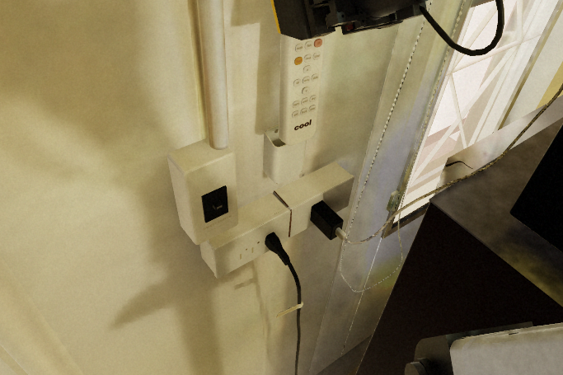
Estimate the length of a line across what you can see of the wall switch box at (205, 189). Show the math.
Actual size ≈ 7.3 cm
Edge pixels: (174, 196), (236, 184)
Size in the image = √((236 − 174)² + (196 − 184)²) = 63 px
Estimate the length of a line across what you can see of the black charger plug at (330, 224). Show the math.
Actual size ≈ 6.7 cm
Edge pixels: (312, 206), (344, 238)
Size in the image = √((344 − 312)² + (238 − 206)²) = 45 px
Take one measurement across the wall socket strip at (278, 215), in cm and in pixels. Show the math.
Actual size ≈ 25.4 cm
Edge pixels: (202, 257), (352, 175)
Size in the image = √((352 − 202)² + (257 − 175)²) = 171 px
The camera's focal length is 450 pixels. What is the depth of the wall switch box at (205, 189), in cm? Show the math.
Distance = focal length × actual size / size in the image = 450 × 7.3 / 63 = 52.1 cm
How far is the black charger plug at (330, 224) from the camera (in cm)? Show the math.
Distance = focal length × actual size / size in the image = 450 × 6.7 / 45 = 67.0 cm
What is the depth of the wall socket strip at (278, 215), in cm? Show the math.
Distance = focal length × actual size / size in the image = 450 × 25.4 / 171 = 66.8 cm
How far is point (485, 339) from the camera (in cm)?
27.0
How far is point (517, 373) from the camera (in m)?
0.241
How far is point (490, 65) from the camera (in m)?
1.034
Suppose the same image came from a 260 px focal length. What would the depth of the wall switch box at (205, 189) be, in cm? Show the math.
Distance = focal length × actual size / size in the image = 260 × 7.3 / 63 = 30.1 cm
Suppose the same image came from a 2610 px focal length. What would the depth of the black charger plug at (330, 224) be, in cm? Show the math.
Distance = focal length × actual size / size in the image = 2610 × 6.7 / 45 = 388.6 cm
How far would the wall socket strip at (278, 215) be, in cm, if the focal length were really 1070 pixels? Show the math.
Distance = focal length × actual size / size in the image = 1070 × 25.4 / 171 = 158.9 cm
